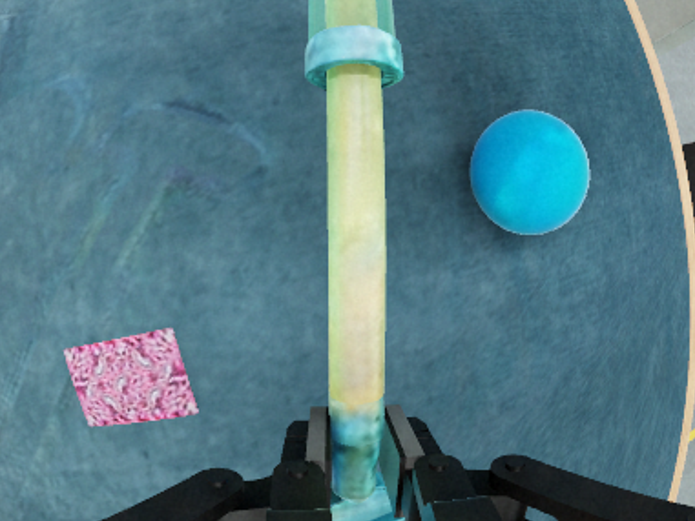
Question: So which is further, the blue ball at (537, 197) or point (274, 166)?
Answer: point (274, 166)

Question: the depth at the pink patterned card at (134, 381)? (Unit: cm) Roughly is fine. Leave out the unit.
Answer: 22

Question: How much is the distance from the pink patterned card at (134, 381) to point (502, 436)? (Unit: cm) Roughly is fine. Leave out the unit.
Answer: 24

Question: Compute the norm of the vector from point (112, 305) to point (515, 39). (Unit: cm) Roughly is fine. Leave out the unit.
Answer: 31

